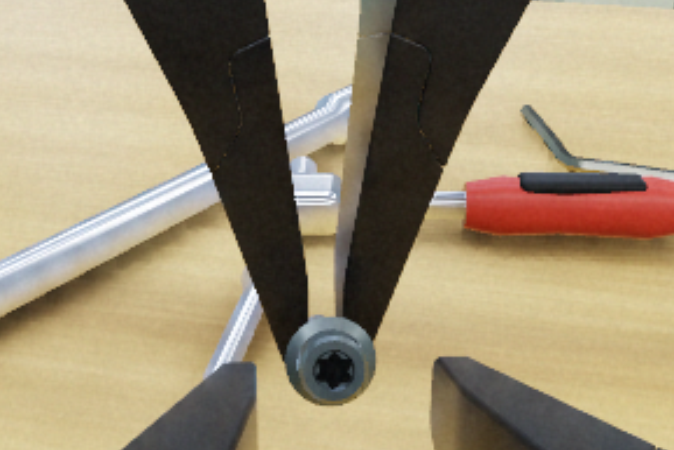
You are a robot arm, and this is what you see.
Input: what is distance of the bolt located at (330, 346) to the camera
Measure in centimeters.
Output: about 12 cm
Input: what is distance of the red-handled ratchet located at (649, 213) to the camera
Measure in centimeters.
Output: about 29 cm
